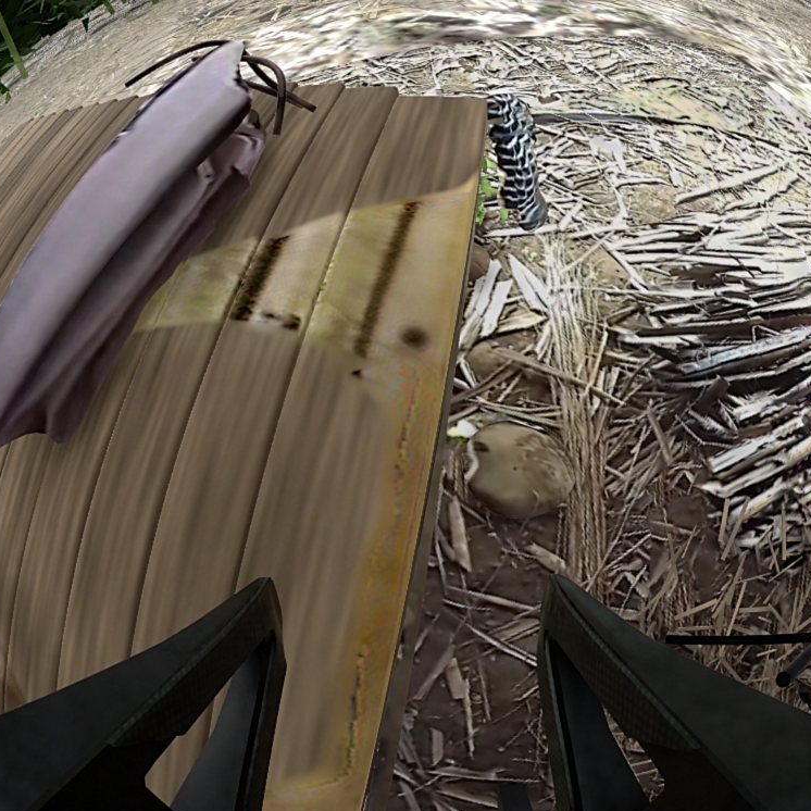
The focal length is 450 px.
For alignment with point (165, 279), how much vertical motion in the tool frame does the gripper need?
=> In the wrist view, the vertical jog that puts the tool tip in line with point (165, 279) is 2.5 inches up.
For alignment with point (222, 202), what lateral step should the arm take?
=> The lateral move that lines the hand up with point (222, 202) is 4.0 inches to the left.
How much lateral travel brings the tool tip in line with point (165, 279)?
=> For the fingers to line up with point (165, 279), the hand should shift 4.8 inches to the left.
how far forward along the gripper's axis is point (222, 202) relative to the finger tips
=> Along the tool axis, point (222, 202) sits beyond the tool tip by 6.7 inches.
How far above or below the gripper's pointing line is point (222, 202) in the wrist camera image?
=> For the arm to point straight at point (222, 202), its up/down shift in the gripper's own frame is 4.0 inches up.
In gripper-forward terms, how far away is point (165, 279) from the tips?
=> The forward distance from the fingertips along the tool axis to point (165, 279) is 5.4 inches.
